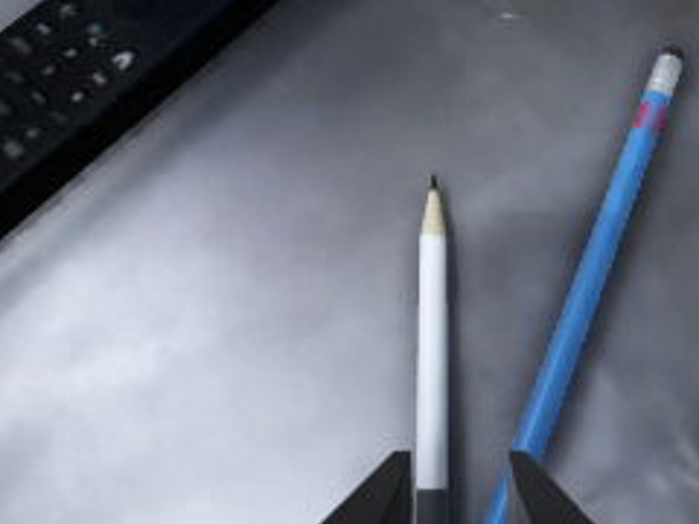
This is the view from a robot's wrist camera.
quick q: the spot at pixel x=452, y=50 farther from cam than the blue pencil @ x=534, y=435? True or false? True.
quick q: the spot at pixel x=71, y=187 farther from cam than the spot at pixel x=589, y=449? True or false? True.
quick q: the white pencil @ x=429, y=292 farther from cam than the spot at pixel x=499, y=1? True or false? False.
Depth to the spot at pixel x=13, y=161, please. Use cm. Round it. 19 cm.
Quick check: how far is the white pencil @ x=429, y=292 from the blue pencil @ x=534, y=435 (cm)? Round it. 4 cm.
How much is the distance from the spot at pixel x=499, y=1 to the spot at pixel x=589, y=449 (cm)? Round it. 14 cm.
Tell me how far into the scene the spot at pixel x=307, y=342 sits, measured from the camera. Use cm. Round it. 19 cm.
